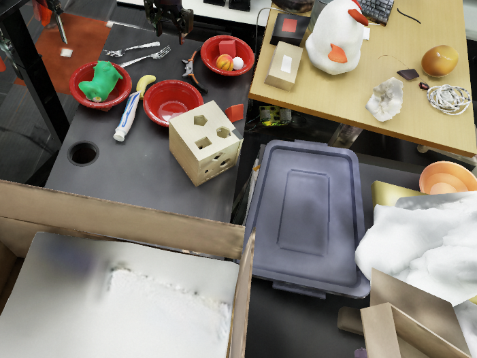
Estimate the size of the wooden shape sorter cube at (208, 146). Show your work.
Physical span ≈ 20.0 cm
Edge pixels: (188, 110), (222, 172)
Apparent span = sqrt((222 - 188)^2 + (172 - 110)^2) = 71 px
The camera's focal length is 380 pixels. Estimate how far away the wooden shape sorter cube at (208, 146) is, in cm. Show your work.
Distance = focal length * physical span / apparent span = 380 * 20.0 / 71 = 107.0 cm
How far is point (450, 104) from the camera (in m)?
1.28
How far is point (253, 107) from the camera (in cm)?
216.7
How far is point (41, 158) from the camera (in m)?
1.84
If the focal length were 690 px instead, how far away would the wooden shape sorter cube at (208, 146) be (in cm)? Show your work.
Distance = focal length * physical span / apparent span = 690 * 20.0 / 71 = 194.4 cm
